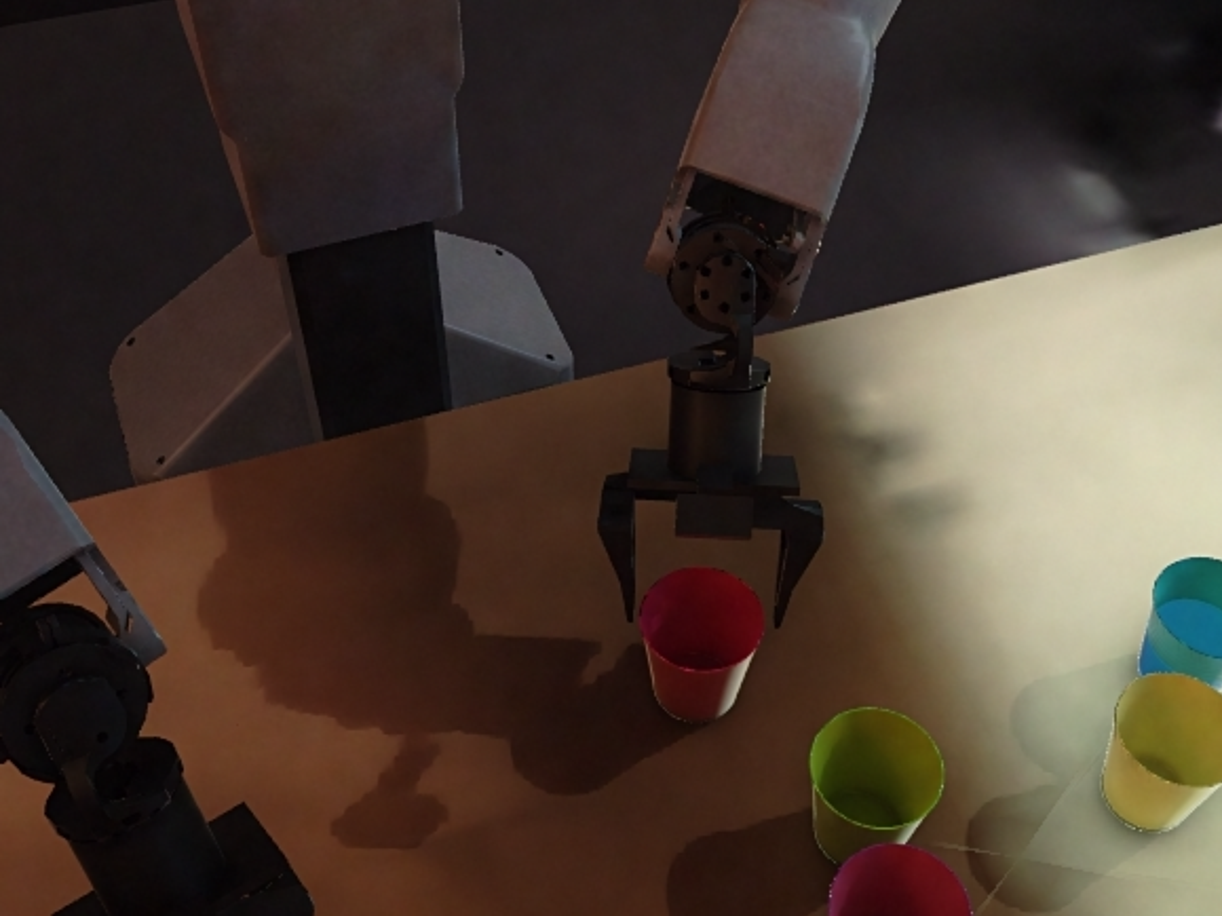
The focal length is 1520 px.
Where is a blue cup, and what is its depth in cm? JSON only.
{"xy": [1214, 617], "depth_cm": 99.2}
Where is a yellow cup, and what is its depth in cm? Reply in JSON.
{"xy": [1153, 762], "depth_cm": 96.6}
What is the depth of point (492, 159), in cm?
248.2
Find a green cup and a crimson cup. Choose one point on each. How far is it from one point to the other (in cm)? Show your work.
Green cup: pixel (870, 758), depth ≈ 92.2 cm
Crimson cup: pixel (701, 684), depth ≈ 92.2 cm
Offset across the image ≈ 11.1 cm
Depth offset = 92.2 - 92.2 = 0.0 cm
Straight-line distance = sqrt(offset across the image^2 + depth offset^2) = sqrt(11.1^2 + 0.0^2) = 11.1 cm
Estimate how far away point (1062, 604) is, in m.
1.047
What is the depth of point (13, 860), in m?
0.897
